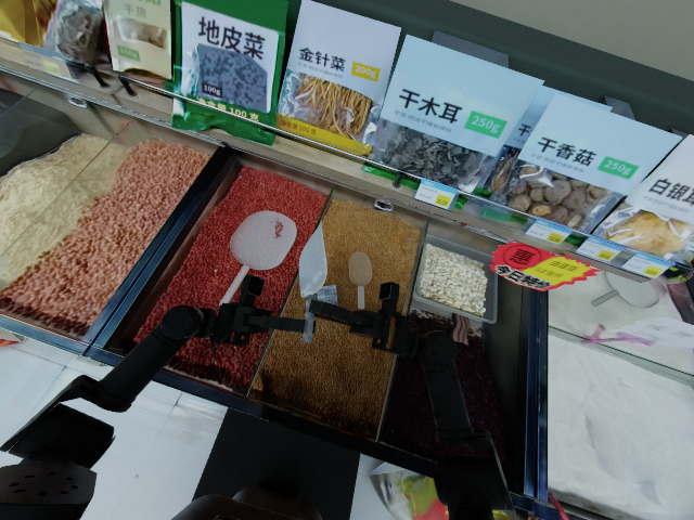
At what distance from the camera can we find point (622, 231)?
46.5cm

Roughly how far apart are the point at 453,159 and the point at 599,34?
1.417ft

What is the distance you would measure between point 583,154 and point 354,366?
0.731 meters

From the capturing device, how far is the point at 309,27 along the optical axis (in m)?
0.461

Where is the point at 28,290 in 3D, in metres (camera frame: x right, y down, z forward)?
(-0.974, 0.095, 0.743)

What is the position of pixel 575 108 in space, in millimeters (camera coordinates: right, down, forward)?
(360, -239, 383)

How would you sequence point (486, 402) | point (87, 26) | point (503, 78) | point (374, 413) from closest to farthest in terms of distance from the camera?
point (503, 78), point (87, 26), point (374, 413), point (486, 402)

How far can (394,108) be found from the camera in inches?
16.27

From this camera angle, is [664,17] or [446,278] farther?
[446,278]

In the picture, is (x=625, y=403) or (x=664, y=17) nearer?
(x=664, y=17)

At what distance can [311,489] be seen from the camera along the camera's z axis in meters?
0.921

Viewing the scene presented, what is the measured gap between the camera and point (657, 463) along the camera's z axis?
779mm

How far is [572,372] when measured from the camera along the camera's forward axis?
86.8 cm

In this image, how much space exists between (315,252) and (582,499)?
41.76 inches

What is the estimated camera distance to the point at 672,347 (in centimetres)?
72.9

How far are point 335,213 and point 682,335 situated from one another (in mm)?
1073

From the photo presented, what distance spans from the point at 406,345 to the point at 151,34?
0.851 metres

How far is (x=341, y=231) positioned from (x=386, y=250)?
18.4 cm

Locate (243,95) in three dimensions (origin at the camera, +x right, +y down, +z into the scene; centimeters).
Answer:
(-19.7, -31.3, 46.2)

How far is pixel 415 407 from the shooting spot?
73.3 cm

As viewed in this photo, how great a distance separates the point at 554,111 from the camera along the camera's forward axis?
38.8cm

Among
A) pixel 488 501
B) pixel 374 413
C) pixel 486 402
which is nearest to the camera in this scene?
pixel 488 501

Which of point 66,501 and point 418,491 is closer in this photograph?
point 66,501
